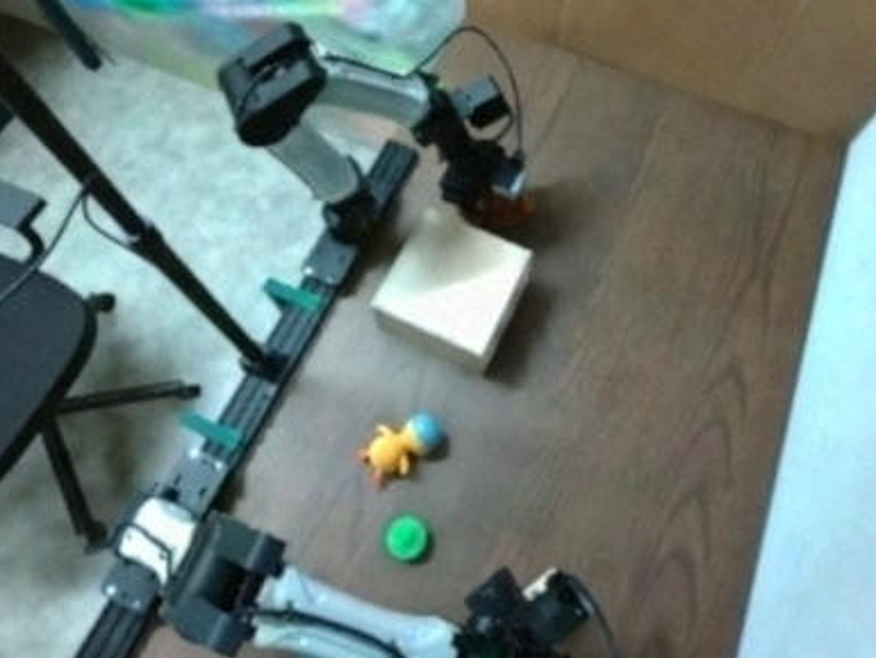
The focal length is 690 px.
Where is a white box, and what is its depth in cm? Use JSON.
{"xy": [449, 317], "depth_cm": 100.6}
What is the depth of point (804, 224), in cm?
121.4
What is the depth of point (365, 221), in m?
1.128
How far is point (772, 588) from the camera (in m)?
0.883
